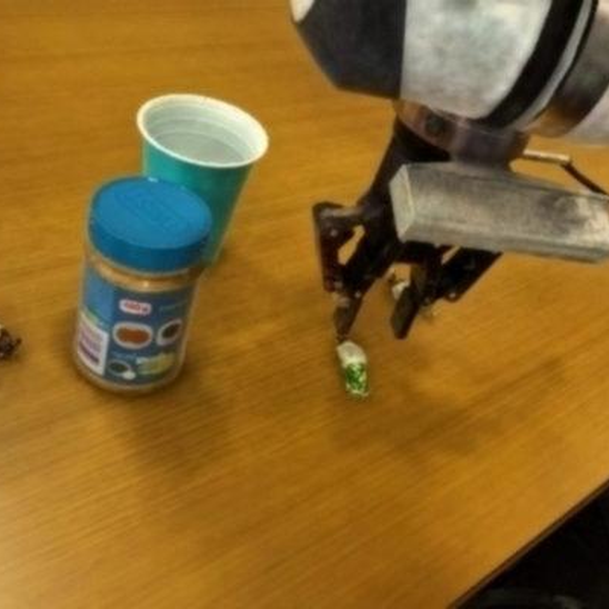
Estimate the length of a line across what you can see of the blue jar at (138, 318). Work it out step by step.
True span ≈ 7.0 cm
Opposite edges: (79, 308), (188, 328)
Span in pixels = √((188 - 79)² + (328 - 308)²) = 111 px
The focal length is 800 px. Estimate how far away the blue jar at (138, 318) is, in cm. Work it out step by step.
Distance = focal length × true span / span in pixels = 800 × 7.0 / 111 = 50.5 cm
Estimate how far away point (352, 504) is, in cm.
53.6
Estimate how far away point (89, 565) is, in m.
0.451
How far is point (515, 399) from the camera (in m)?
0.663
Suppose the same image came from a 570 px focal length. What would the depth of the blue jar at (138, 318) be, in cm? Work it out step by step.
Distance = focal length × true span / span in pixels = 570 × 7.0 / 111 = 35.9 cm
